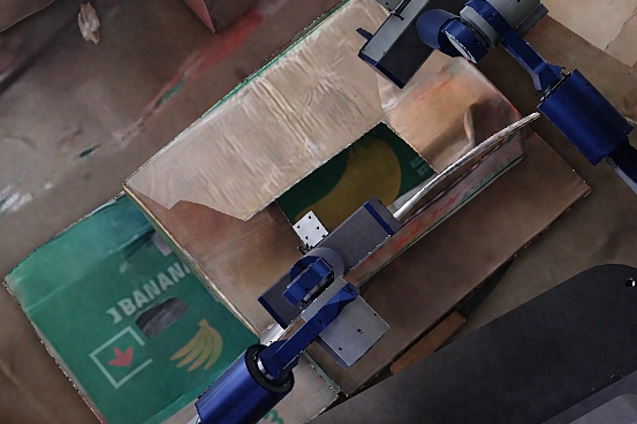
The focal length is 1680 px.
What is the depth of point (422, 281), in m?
2.227
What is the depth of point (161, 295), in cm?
220.8
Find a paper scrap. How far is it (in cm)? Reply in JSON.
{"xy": [89, 33], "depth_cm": 229.9}
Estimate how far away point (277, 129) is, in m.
2.076
